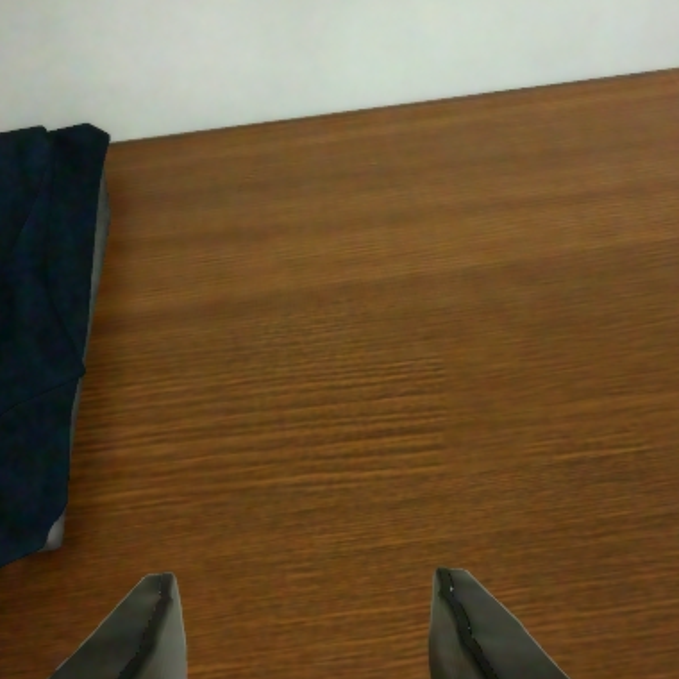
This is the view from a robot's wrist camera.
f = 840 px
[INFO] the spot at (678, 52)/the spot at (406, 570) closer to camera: The spot at (406, 570)
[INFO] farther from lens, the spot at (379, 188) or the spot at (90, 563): The spot at (379, 188)
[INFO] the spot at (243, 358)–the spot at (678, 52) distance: 0.305 m
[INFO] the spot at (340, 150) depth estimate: 0.423 m
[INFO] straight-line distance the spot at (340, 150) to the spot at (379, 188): 0.042 m
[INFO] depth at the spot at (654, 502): 0.256 m
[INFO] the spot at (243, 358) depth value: 0.316 m
